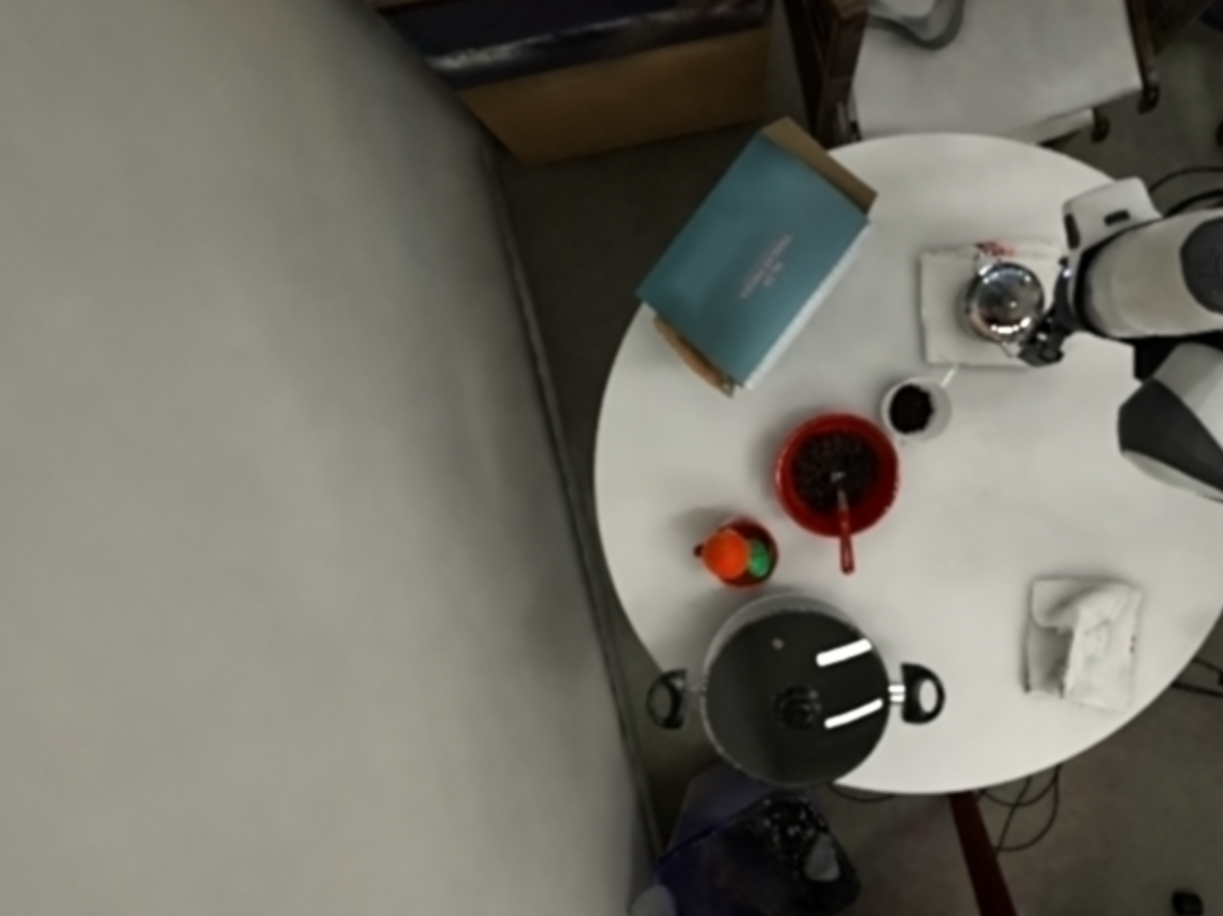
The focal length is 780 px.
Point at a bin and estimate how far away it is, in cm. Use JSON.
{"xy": [756, 857], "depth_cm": 185.0}
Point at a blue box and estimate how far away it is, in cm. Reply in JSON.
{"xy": [756, 250], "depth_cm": 86.4}
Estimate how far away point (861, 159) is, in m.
1.015
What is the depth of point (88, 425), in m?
0.528
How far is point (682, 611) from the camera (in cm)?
110.9
